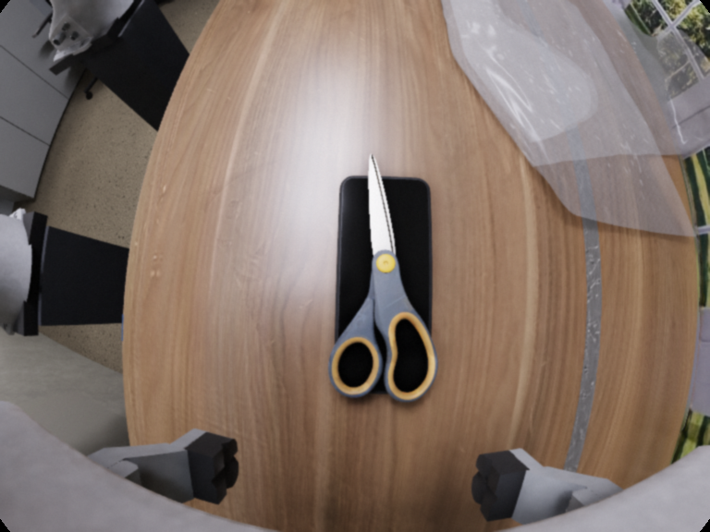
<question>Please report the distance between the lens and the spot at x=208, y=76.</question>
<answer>27.3cm</answer>
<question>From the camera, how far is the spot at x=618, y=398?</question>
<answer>21.6cm</answer>
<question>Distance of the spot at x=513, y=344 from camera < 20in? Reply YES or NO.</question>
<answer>YES</answer>
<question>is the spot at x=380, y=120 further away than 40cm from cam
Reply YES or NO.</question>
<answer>NO</answer>
